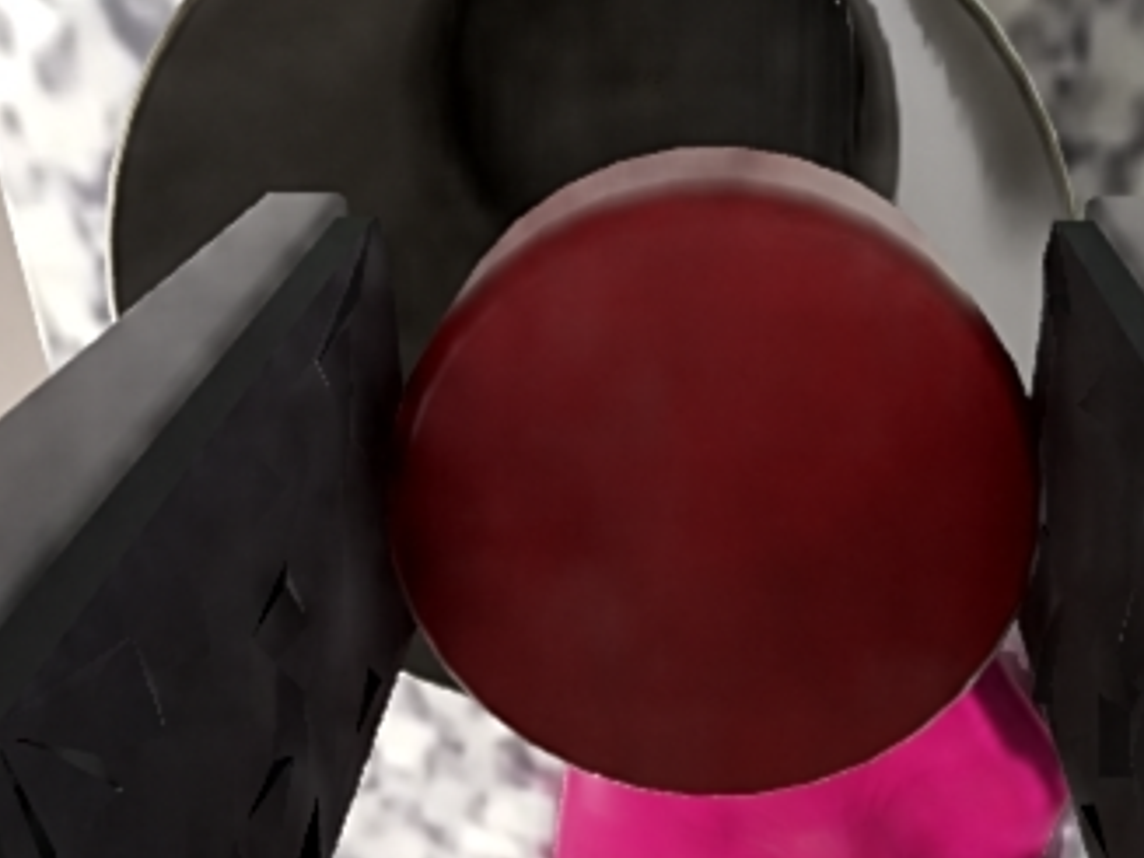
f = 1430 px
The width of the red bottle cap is 3.3 cm.
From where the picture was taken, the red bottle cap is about 7.2 cm away.
